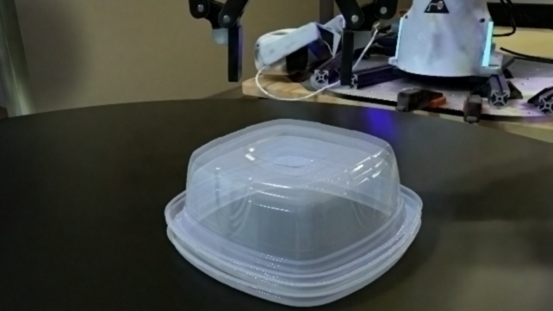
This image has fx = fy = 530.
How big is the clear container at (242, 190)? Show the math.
True size ≈ 16.9 cm
Edges: (187, 166), (406, 232)
Size in the image = √((406 - 187)² + (232 - 166)²) = 229 px
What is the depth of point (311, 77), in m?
0.994
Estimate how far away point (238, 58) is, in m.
0.371
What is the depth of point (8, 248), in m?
0.430
